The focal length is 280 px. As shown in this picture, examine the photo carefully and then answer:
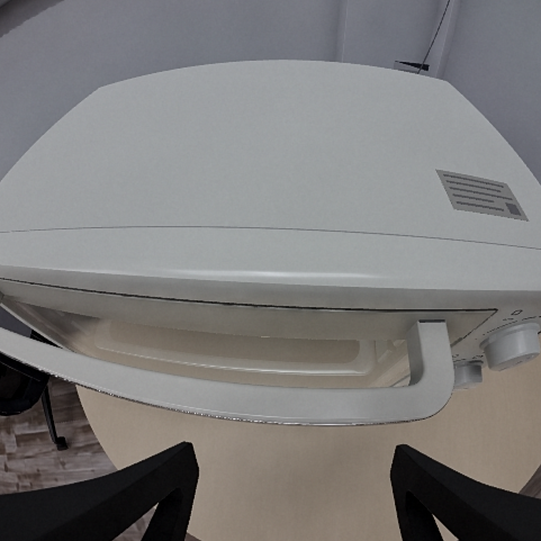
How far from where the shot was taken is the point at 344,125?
0.14 metres

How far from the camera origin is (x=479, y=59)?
903mm

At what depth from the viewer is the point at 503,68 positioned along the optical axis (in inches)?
31.34

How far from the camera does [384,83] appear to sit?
187 millimetres

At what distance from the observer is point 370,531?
21.0cm

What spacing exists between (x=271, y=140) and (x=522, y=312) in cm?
14.8

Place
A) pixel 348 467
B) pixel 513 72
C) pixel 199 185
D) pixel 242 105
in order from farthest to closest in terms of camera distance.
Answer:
pixel 513 72
pixel 348 467
pixel 242 105
pixel 199 185

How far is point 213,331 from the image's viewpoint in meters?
0.13

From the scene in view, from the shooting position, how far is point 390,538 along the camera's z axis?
200 mm

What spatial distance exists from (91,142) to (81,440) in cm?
132.2

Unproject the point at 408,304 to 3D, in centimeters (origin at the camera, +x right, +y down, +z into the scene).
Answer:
(4.8, 1.2, 8.9)

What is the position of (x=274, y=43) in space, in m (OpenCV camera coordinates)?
(-0.013, -1.145, 1.106)

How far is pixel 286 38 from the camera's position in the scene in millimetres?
1095

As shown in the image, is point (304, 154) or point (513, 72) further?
point (513, 72)

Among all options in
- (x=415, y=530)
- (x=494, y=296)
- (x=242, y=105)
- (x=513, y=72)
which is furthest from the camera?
(x=513, y=72)

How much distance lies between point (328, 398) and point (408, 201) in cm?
8.2

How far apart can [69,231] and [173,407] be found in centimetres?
9.0

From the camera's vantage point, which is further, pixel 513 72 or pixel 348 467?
pixel 513 72

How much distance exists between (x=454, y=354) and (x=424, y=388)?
0.252 feet

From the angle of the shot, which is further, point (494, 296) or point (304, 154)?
point (304, 154)

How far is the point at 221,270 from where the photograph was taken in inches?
3.53

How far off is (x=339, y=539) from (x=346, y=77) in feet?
1.55

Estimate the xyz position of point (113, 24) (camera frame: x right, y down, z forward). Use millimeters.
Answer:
(-754, -1086, 789)
